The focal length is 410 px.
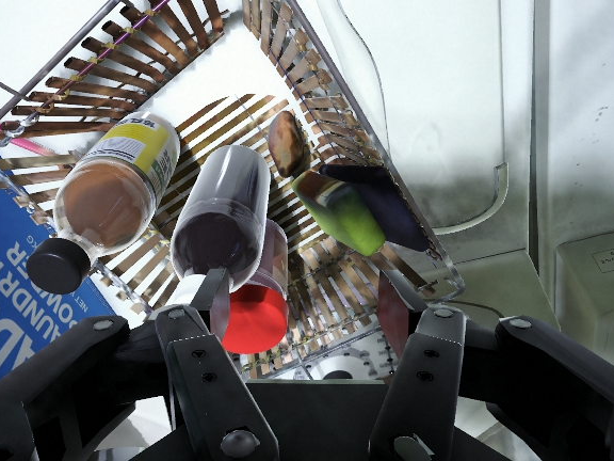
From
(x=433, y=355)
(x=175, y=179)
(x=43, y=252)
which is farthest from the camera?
(x=175, y=179)

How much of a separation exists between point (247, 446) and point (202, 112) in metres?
0.343

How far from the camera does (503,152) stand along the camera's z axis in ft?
1.282

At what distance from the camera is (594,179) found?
1.387ft

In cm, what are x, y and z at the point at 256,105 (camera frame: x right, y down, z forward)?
(-4.6, -11.1, 36.0)

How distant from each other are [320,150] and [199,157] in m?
0.115

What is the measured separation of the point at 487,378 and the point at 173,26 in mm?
293

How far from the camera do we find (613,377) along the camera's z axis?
0.288 ft

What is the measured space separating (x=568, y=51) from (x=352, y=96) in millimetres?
218

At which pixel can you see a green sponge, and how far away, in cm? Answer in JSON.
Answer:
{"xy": [344, 224], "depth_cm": 33.4}

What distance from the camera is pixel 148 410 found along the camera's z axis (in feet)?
1.510

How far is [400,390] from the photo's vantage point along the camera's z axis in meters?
0.075

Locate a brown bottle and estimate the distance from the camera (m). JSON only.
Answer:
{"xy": [123, 193], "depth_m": 0.257}

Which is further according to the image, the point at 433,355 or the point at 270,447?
the point at 433,355

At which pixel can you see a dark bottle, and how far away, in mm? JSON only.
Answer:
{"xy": [225, 226], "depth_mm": 265}

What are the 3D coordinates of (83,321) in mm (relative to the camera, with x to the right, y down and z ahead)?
(-60, 24, 105)

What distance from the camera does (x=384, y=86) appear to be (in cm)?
34.6

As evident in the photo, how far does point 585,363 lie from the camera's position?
0.303 feet

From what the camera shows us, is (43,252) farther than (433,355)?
Yes

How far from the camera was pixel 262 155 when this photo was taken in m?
0.387
